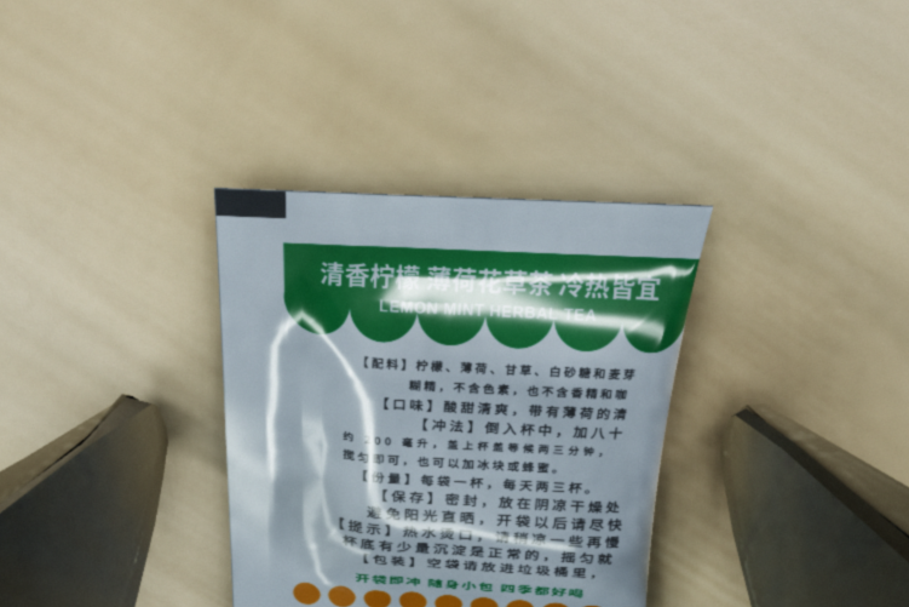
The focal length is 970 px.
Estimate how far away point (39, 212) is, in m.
0.145
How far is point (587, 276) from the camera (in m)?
0.137
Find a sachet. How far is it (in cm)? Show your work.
Position in the image: (454, 498)
Edges: (225, 418), (664, 434)
Size in the image = √((664 − 225)² + (434 − 418)²) = 439 px
Physical size ≈ 6.6 cm
Depth = focal length × physical size ÷ size in the image = 970 × 6.6 ÷ 439 = 14.6 cm
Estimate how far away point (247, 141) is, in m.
0.139
